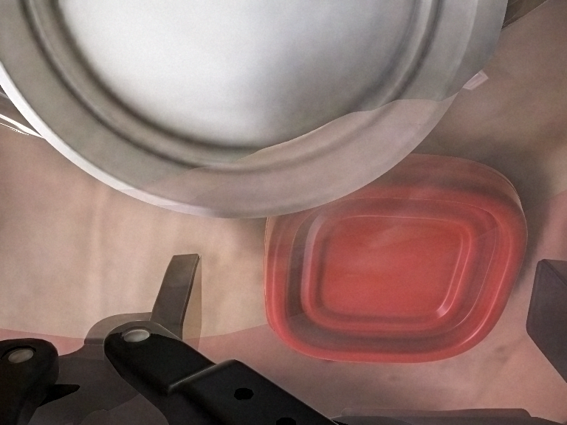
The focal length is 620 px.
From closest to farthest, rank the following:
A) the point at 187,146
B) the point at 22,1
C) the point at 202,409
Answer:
the point at 202,409
the point at 22,1
the point at 187,146

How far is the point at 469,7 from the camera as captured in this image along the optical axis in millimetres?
115

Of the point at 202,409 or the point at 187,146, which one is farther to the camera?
the point at 187,146

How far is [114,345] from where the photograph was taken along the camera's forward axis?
107 mm

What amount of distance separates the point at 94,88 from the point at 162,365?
0.217 ft

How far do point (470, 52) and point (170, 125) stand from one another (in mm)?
67

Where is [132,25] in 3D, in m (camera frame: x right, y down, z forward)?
(-0.031, -0.039, 0.129)

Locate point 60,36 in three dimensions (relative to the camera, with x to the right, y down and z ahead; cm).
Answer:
(-4.6, -3.7, 13.0)

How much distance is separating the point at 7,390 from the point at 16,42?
0.222 ft

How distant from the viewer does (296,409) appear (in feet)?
0.28

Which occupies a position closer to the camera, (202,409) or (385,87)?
(202,409)

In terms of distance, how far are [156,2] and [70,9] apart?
0.70 inches

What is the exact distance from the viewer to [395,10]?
0.13 metres

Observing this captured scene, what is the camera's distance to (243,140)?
0.480 ft

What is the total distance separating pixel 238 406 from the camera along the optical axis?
0.285 ft

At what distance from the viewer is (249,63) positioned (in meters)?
0.13

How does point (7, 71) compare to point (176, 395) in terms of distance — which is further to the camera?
point (7, 71)

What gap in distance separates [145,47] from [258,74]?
0.02 metres

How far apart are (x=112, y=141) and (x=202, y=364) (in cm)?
6.0

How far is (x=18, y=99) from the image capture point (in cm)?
12.5

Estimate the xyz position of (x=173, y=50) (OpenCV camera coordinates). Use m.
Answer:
(-0.023, -0.034, 0.132)

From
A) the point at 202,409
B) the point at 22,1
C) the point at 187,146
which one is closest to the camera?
the point at 202,409

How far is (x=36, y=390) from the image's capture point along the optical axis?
0.319ft
